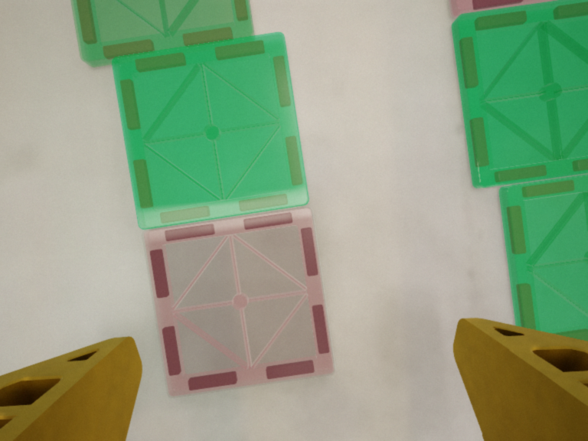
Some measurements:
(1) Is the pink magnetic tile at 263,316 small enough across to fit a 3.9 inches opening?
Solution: yes
